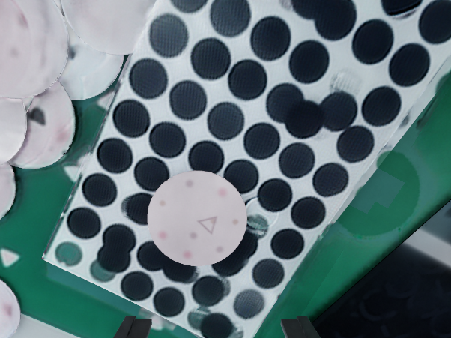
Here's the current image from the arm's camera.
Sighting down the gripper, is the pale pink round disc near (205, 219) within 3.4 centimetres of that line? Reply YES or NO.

NO

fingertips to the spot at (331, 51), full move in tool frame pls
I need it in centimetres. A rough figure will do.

right by 5 centimetres, then up by 13 centimetres, then forward by 1 centimetre

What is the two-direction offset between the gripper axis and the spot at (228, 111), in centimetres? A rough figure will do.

right by 1 centimetre, then up by 10 centimetres

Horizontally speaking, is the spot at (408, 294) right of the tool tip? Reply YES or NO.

YES

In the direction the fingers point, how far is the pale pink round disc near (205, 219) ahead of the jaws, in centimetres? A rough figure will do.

1 centimetre

